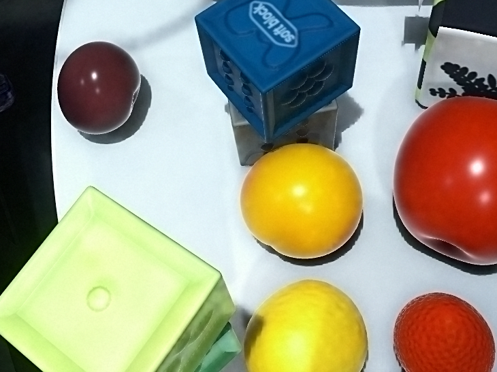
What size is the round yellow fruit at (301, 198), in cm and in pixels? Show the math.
Physical size ~ 5.9 cm
Edges: (250, 168), (354, 230)
Size in pixels = sqrt((354 - 250)**2 + (230 - 168)**2) = 121 px
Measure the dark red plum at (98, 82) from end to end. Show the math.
Physical size ~ 5.4 cm
Edges: (82, 131), (112, 43)
Size in pixels = sqrt((112 - 82)**2 + (131 - 43)**2) = 93 px
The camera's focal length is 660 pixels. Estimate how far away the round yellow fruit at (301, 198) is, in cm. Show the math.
Distance = focal length * physical size / size in pixels = 660 * 5.9 / 121 = 32.2 cm
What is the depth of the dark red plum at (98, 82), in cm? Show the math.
Distance = focal length * physical size / size in pixels = 660 * 5.4 / 93 = 38.3 cm
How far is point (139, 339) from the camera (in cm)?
19.6
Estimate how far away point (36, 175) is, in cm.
125.1
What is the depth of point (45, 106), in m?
1.320
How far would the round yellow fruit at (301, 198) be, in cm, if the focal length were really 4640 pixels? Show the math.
Distance = focal length * physical size / size in pixels = 4640 * 5.9 / 121 = 226.2 cm
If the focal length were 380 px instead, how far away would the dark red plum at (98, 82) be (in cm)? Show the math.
Distance = focal length * physical size / size in pixels = 380 * 5.4 / 93 = 22.1 cm
